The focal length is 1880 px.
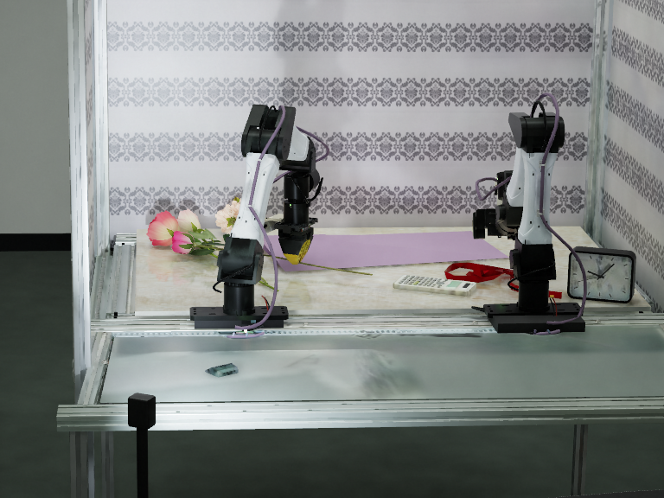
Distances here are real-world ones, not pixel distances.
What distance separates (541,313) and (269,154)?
25.64 inches

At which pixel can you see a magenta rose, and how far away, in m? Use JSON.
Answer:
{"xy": [180, 241], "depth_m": 4.308}

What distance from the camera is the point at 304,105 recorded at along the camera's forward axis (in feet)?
15.00

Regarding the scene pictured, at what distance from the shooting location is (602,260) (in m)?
4.04

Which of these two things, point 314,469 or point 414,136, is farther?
point 314,469

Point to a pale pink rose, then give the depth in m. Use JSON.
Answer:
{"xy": [188, 217], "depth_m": 4.460}

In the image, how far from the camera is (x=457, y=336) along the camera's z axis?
3.79 meters

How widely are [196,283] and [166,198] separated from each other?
0.50 metres

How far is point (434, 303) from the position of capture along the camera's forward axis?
4.02 m

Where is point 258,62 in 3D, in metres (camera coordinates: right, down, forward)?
(-0.178, -0.449, 4.534)

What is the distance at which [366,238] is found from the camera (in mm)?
4517

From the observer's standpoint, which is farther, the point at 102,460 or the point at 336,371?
the point at 102,460

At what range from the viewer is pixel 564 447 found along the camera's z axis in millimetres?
5423

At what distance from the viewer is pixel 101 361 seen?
3.58m

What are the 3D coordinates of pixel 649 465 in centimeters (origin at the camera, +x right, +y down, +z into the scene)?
(89.4, 60.9, 529.4)

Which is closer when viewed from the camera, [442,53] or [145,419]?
[145,419]

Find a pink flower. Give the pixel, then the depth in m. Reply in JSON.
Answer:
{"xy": [161, 229], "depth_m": 4.407}

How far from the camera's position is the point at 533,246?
3862mm

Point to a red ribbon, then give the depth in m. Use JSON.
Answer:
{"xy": [475, 276], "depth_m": 4.176}

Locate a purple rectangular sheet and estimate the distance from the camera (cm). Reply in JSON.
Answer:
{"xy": [454, 241], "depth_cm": 451.5}

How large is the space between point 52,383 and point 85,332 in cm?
239.9

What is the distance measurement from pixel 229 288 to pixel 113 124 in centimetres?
87.4
